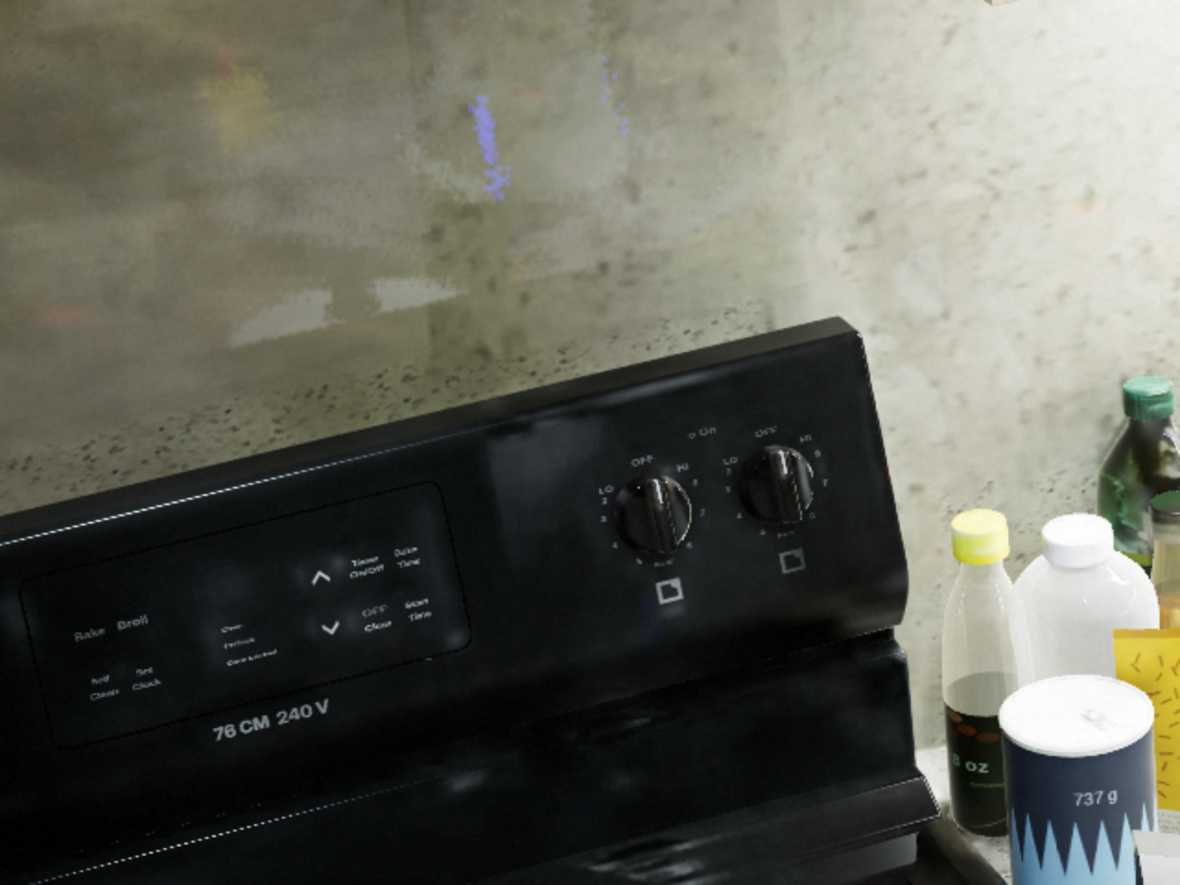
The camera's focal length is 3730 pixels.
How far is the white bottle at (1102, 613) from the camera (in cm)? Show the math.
Actual size ≈ 8.6 cm
Endpoints: (1008, 624), (1157, 607)
Apparent size = sqrt((1157 - 1008)^2 + (624 - 607)^2) = 150 px
Depth = focal length * actual size / apparent size = 3730 * 8.6 / 150 = 213.9 cm
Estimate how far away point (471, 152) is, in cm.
209.7
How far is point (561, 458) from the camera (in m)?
2.067
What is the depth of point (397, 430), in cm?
205.8
